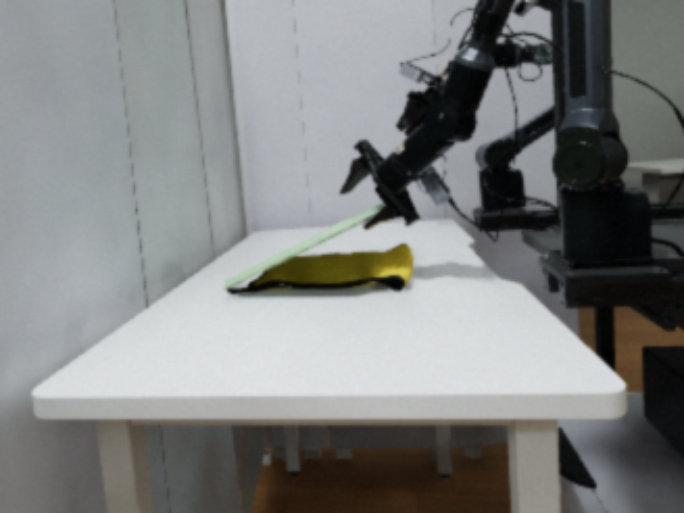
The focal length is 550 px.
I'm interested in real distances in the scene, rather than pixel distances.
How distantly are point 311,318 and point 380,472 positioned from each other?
1.14 meters

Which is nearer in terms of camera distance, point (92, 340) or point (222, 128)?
point (92, 340)

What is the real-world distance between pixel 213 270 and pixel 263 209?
22.65 inches

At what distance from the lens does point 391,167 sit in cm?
87.8

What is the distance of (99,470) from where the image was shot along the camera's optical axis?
76.2 centimetres

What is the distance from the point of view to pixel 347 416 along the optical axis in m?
0.54

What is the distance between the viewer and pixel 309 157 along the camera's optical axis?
1.67m

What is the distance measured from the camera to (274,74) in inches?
63.91

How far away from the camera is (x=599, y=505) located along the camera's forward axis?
1.02 metres

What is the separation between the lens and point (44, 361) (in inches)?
25.40

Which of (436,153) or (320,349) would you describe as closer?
(320,349)

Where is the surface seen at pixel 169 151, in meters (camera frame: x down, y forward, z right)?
(-0.211, 1.066, -0.345)

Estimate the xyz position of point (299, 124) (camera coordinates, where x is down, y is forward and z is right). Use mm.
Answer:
(-403, 1651, -130)

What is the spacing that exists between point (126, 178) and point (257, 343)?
373mm

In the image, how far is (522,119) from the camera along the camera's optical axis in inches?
66.05

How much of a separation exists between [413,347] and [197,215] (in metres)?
0.72

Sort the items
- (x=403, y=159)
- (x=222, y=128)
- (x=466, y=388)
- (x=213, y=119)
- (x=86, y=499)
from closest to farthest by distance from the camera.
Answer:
(x=466, y=388) < (x=86, y=499) < (x=403, y=159) < (x=213, y=119) < (x=222, y=128)

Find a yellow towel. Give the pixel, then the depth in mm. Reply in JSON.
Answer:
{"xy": [388, 270], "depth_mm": 945}

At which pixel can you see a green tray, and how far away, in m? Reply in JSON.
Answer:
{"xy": [259, 270], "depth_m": 0.880}
